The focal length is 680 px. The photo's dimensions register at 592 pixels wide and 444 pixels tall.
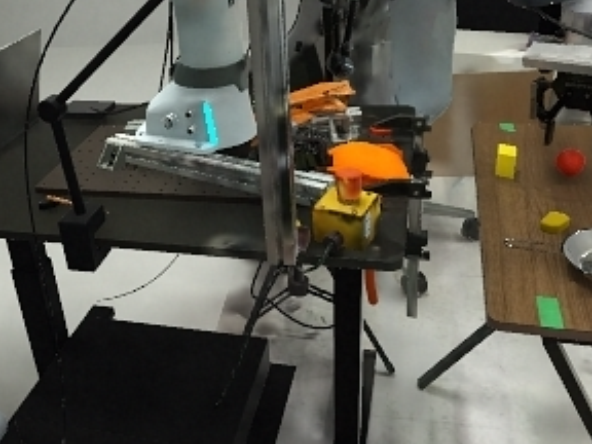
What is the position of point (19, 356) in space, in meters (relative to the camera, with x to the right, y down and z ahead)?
(-0.788, 0.384, 1.861)

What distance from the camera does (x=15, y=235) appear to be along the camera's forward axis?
1071 millimetres

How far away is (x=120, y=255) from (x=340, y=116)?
126.7cm

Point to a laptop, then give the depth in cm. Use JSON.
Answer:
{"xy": [3, 89], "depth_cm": 130.7}

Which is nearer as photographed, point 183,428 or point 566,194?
point 566,194

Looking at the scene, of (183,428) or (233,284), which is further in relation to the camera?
(233,284)

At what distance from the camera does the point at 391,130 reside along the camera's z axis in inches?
52.32

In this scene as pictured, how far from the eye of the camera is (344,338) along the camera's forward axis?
1.367 m

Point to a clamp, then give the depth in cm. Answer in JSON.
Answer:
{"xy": [412, 253], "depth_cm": 112.8}

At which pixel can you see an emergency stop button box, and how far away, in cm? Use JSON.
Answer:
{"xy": [340, 220], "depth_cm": 98.0}

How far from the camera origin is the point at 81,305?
6.790 feet

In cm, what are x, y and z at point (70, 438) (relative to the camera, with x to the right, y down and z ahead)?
(-47.4, 45.5, 139.1)

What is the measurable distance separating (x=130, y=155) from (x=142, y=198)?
136 mm

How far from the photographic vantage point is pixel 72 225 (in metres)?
1.014

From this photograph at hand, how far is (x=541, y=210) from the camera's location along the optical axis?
1.087m

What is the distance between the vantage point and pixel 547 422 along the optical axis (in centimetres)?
167.4

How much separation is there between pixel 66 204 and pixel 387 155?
559 millimetres

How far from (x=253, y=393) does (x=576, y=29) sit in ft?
3.064

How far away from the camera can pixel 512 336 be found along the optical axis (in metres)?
1.939
